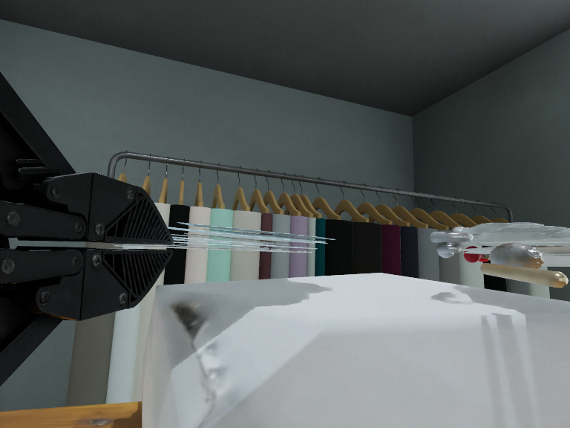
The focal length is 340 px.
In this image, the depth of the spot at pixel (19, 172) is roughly 9.8 centimeters.
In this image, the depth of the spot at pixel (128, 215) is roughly 14.6 centimeters.
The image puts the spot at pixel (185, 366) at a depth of 18.0 centimeters.
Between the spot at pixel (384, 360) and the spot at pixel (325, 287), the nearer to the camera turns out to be the spot at pixel (384, 360).
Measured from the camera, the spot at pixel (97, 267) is 12.4 centimeters away.
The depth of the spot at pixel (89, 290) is 12.0 centimeters.
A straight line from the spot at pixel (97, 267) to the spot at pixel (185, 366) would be 8.3 centimeters long.
